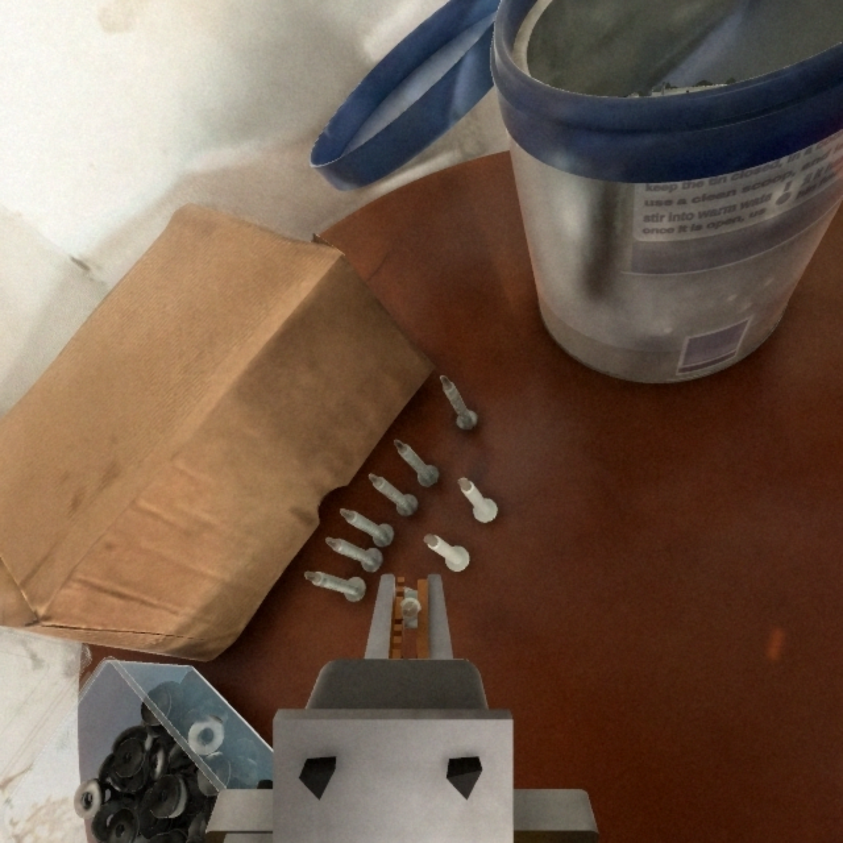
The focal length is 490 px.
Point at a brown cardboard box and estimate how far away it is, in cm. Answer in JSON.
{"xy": [175, 426], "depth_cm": 21.9}
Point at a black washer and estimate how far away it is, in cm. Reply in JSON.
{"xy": [138, 752], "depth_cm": 23.6}
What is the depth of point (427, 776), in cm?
5.5
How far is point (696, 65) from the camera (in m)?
0.236
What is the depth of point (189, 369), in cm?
23.3
